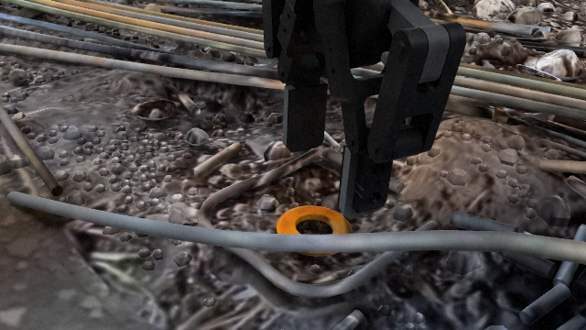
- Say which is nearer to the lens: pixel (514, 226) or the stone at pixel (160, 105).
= pixel (514, 226)
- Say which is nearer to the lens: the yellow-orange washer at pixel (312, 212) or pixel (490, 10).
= yellow-orange washer at pixel (312, 212)
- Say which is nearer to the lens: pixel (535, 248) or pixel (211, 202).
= pixel (535, 248)
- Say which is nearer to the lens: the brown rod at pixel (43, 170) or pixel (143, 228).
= pixel (143, 228)
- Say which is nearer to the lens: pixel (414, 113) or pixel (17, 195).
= pixel (414, 113)
